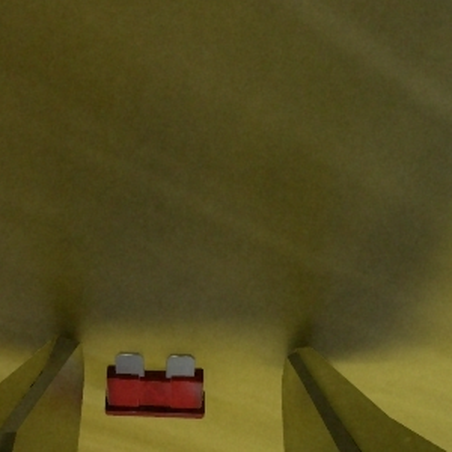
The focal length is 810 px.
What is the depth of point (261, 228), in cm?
11.1
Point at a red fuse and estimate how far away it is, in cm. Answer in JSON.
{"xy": [149, 401], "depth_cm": 15.6}
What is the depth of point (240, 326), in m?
0.136
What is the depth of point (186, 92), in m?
0.089
